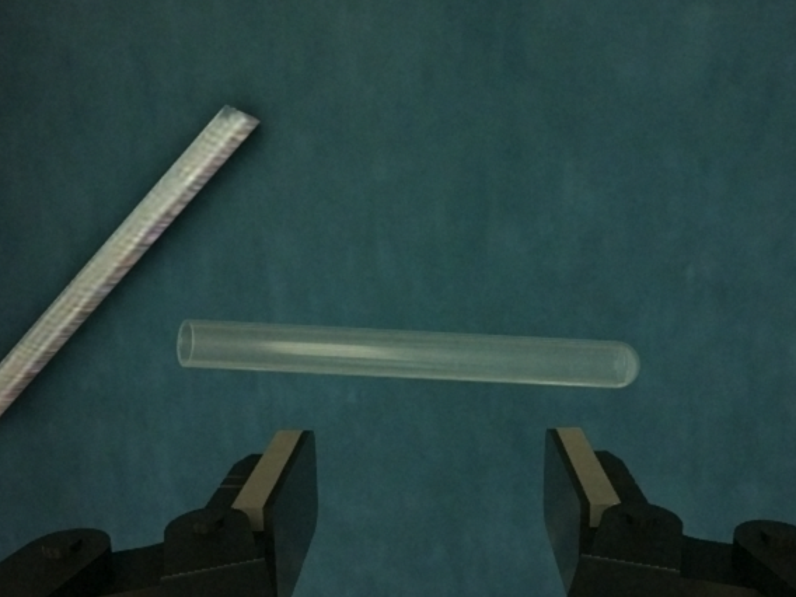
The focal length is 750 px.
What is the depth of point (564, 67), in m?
0.316
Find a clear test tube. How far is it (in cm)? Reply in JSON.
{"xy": [541, 363], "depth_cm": 32.2}
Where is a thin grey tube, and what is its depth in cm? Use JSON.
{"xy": [163, 203], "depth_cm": 30.9}
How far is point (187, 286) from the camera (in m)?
0.332
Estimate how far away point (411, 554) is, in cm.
36.4
